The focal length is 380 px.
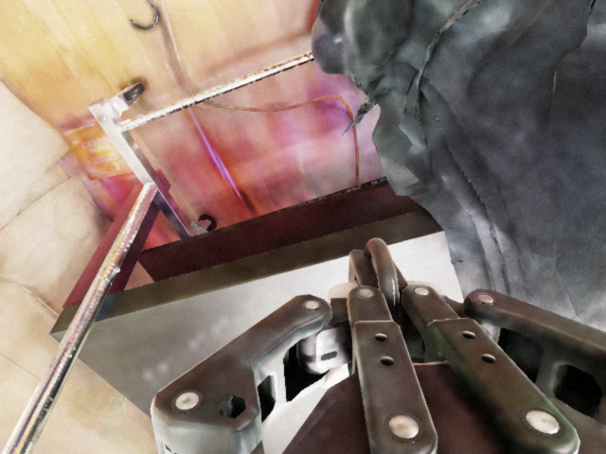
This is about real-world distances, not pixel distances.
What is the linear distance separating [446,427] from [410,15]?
662 millimetres

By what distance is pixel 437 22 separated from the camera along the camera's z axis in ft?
1.897

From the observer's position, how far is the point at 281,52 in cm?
74.1

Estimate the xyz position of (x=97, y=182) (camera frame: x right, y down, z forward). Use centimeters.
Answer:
(-48.5, -10.6, 89.6)

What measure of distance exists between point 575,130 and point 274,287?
1.182 feet

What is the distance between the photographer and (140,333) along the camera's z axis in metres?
0.535

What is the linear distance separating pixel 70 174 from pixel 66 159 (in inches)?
1.54

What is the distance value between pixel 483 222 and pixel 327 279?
7.71 inches

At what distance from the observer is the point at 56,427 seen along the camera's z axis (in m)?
0.680

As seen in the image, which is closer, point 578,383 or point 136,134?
point 578,383

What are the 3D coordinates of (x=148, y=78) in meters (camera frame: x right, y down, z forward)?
(-0.309, -0.296, 0.760)

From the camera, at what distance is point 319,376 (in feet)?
0.395

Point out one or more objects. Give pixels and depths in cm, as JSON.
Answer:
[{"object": "clothes rack", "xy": [47, 393], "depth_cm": 41.7}]

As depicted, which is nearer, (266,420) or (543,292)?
(266,420)

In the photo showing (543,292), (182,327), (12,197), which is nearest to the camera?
(543,292)

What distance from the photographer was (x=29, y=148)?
733 millimetres

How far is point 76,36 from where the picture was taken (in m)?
0.708

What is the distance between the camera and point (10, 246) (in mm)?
637
